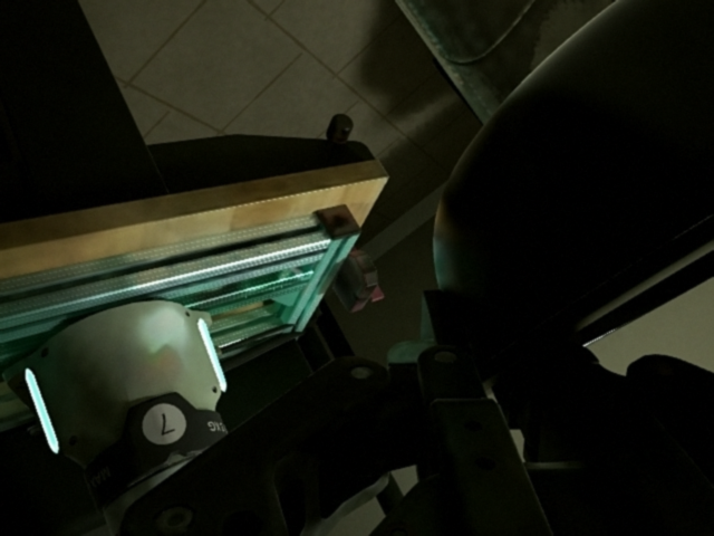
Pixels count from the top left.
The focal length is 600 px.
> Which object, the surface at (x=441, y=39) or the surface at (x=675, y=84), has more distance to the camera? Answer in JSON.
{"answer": "surface at (x=441, y=39)"}
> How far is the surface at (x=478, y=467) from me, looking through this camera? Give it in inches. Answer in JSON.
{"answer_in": 3.4}
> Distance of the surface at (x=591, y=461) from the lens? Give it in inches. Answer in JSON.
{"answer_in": 3.9}
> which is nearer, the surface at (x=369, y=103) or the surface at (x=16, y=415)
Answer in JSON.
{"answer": "surface at (x=16, y=415)"}
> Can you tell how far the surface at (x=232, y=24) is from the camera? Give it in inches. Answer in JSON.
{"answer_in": 50.6}
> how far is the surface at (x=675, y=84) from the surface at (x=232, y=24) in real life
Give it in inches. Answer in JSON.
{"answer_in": 52.0}
